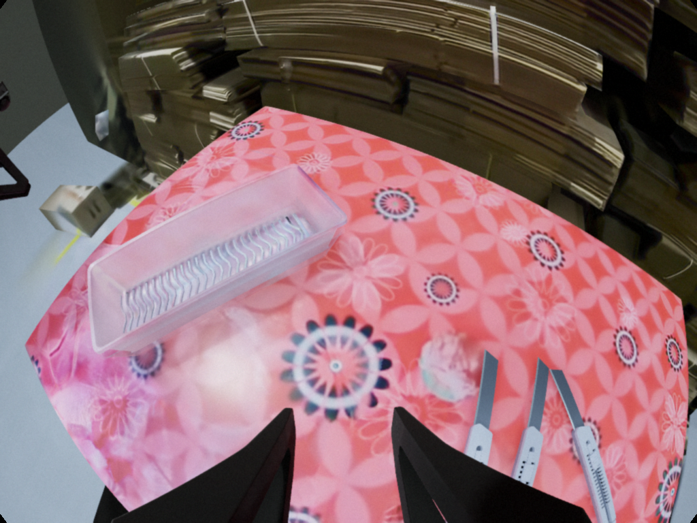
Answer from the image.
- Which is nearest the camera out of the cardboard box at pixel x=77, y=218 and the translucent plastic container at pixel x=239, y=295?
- The translucent plastic container.
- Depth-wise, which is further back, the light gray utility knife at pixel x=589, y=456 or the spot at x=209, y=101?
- The spot at x=209, y=101.
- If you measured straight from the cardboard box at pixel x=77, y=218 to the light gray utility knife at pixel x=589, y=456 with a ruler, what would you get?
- 2.061 m.
